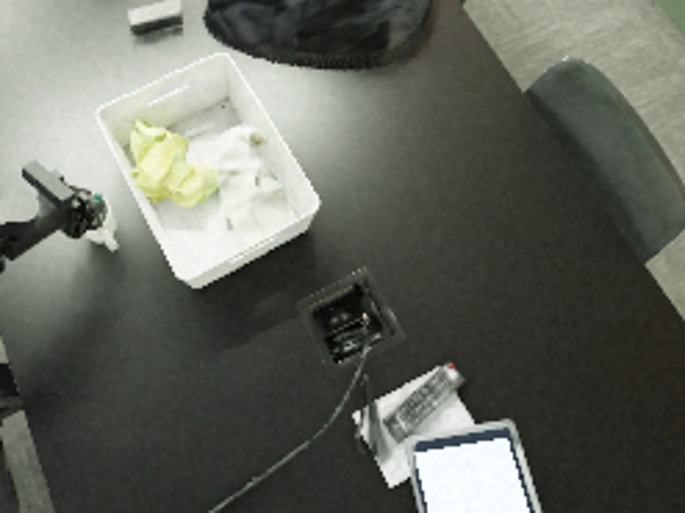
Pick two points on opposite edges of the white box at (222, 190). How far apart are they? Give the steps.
True span ≈ 40.0 cm
Edge pixels: (163, 77), (257, 257)
Span in the image = √((257 - 163)² + (257 - 77)²) = 203 px
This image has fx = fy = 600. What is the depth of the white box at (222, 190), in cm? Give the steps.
Depth = focal length × true span / span in the image = 600 × 40.0 / 203 = 118.2 cm
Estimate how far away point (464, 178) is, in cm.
130.2
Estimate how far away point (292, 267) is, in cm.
121.5
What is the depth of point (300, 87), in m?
1.372
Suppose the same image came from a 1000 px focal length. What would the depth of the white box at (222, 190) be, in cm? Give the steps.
Depth = focal length × true span / span in the image = 1000 × 40.0 / 203 = 197.0 cm
